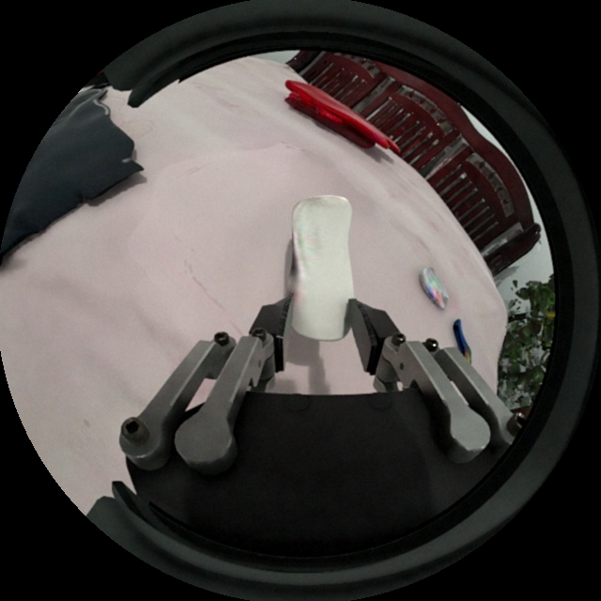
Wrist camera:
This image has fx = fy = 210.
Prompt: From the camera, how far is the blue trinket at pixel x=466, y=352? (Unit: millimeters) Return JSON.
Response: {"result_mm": 335}

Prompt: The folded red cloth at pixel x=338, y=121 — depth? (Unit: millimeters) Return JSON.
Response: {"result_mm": 453}

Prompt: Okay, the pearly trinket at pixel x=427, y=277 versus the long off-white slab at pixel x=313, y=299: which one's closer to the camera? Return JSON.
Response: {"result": "long off-white slab"}

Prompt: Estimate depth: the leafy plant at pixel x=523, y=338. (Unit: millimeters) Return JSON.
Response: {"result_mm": 437}

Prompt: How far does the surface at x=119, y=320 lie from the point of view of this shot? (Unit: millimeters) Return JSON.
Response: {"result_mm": 141}

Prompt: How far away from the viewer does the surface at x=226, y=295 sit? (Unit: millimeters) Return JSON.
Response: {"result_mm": 202}

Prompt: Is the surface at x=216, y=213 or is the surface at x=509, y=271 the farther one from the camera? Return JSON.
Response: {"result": "surface at x=509, y=271"}

